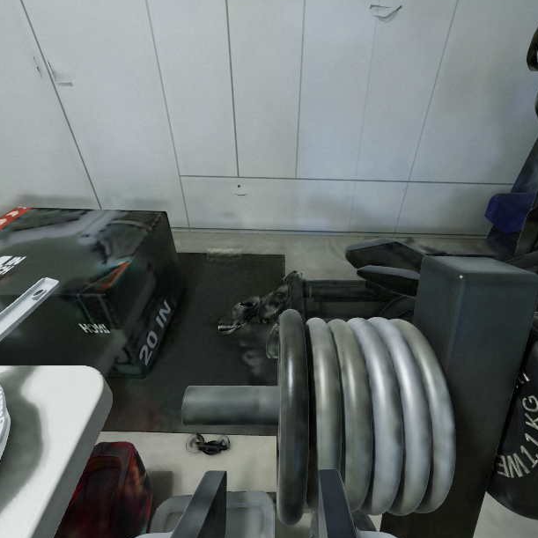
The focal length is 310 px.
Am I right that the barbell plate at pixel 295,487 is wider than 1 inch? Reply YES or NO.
NO
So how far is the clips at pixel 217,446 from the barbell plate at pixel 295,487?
45.2 inches
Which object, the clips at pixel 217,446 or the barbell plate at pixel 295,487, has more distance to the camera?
the clips
